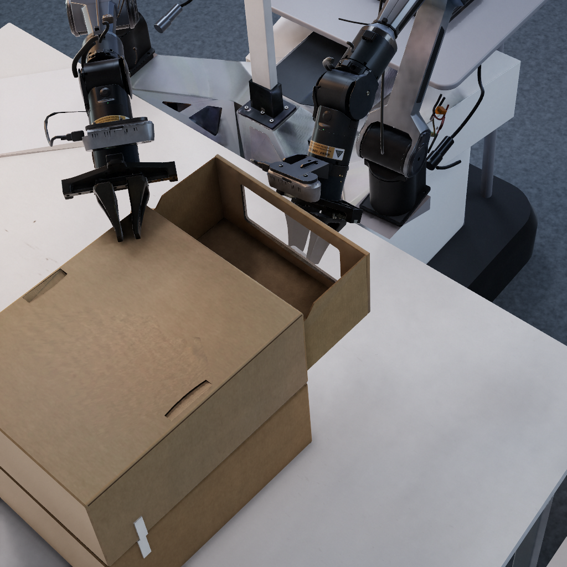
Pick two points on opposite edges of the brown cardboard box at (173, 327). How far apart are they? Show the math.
Real span ≈ 49.0 cm
Edge pixels: (14, 479), (300, 207)
Span in pixels = √((300 - 14)² + (479 - 207)²) = 395 px
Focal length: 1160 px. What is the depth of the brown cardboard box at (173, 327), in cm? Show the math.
Distance from the camera = focal length · real span / span in pixels = 1160 · 49.0 / 395 = 143.9 cm
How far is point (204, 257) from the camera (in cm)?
141.7
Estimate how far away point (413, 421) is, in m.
1.58
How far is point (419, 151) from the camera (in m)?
1.72
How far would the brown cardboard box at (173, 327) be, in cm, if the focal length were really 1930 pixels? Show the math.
Distance from the camera = focal length · real span / span in pixels = 1930 · 49.0 / 395 = 239.4 cm
